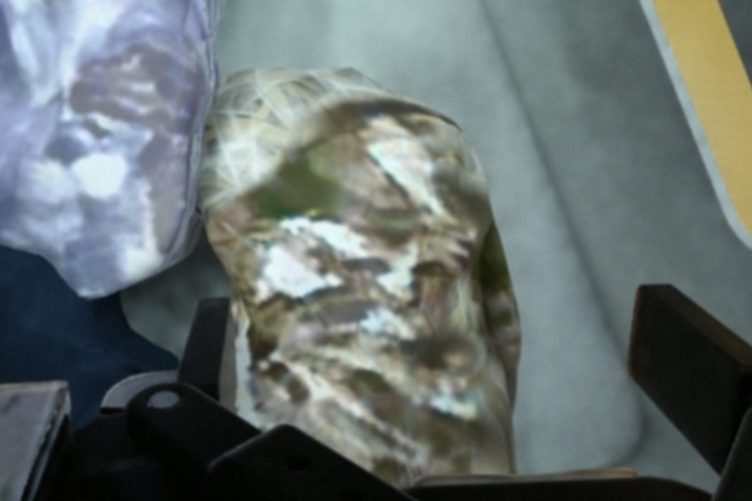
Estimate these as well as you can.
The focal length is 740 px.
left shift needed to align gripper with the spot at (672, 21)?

No

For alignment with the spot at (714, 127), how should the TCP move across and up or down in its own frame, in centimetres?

14.9 centimetres right, 1.3 centimetres up

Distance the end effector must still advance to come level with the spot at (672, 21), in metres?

0.157 metres

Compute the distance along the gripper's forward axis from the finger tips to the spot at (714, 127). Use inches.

5.6 inches

